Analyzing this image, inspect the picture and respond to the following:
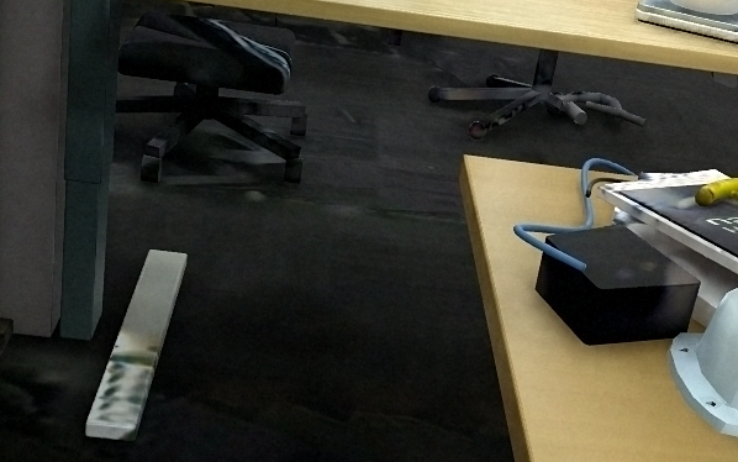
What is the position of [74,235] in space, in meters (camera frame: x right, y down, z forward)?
(-0.482, 0.007, 2.029)

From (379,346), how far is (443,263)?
42.8 cm

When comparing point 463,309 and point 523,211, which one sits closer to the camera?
point 523,211

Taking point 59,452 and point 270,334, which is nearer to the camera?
point 59,452

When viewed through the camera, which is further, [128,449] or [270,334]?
[270,334]

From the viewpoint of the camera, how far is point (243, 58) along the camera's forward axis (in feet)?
9.49

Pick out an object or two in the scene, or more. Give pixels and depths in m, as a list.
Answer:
- kitchen scale (734,29): 1.639 m
- office chair (204,56): 2.866 m
- black box (606,303): 0.959 m

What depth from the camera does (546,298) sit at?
3.388 feet

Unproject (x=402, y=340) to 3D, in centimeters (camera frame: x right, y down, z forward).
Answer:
(6.4, 20.6, 233.0)

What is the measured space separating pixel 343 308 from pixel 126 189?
67.7 centimetres

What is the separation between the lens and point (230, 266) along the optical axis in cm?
251.8

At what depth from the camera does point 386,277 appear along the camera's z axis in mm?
2572

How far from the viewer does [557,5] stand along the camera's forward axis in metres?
1.72

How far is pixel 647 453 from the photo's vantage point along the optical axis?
0.84 m

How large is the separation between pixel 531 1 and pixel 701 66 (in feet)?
0.85

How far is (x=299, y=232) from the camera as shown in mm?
2717

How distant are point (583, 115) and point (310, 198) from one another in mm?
1140

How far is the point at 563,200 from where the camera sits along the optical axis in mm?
1258
